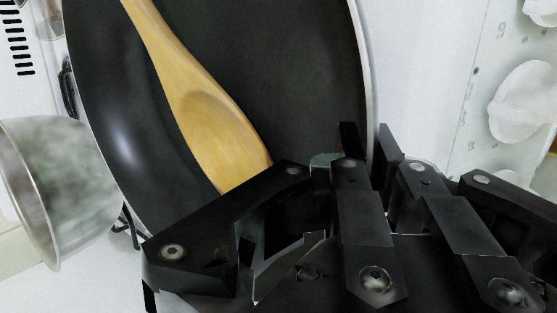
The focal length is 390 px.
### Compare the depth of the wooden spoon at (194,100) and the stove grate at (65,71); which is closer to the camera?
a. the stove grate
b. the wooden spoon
b

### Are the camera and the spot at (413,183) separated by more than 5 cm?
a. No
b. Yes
b

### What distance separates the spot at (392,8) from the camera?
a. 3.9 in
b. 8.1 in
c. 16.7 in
b

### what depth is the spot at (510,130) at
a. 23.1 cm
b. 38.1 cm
a

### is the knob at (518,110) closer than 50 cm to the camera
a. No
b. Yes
b

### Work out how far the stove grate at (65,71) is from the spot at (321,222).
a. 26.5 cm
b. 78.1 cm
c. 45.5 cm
c

